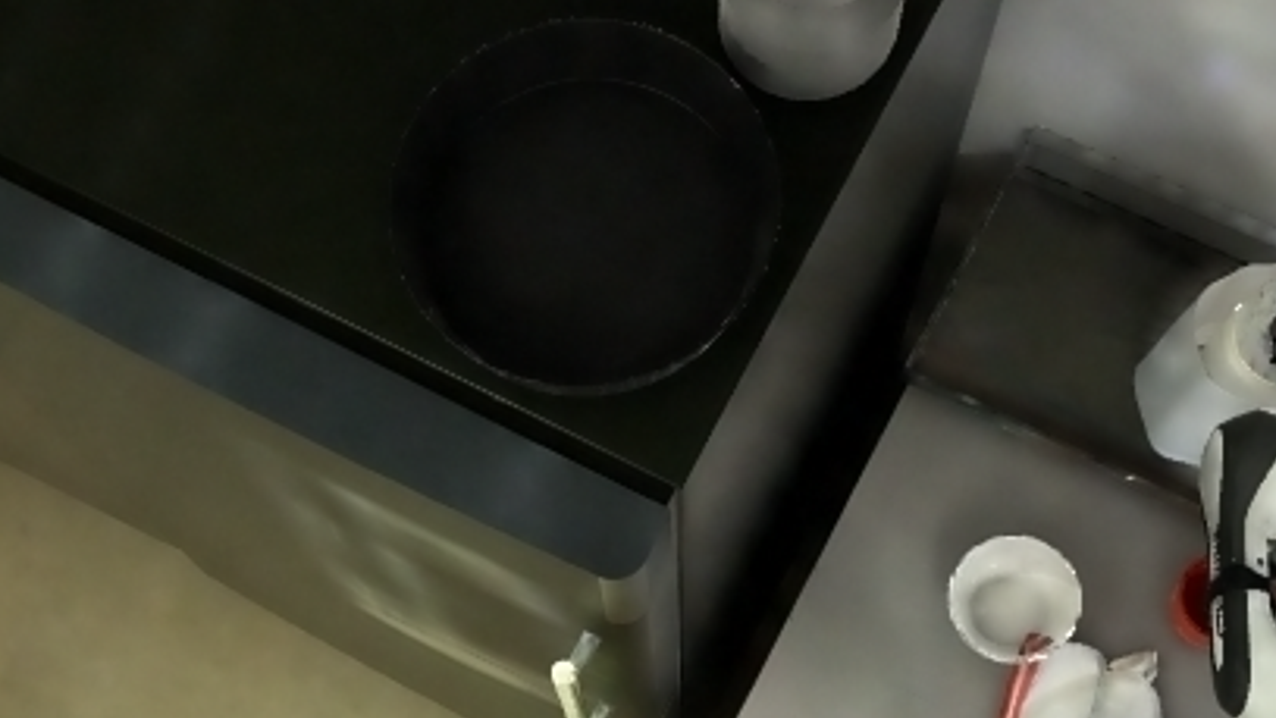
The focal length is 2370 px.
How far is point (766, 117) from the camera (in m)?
1.759
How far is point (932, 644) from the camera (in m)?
2.466
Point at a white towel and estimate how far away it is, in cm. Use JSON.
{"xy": [1067, 713], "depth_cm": 240.0}
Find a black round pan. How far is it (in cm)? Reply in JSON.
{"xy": [606, 214], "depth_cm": 175.6}
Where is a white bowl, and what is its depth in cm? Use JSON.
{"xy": [1045, 584], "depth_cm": 243.9}
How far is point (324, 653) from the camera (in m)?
3.494
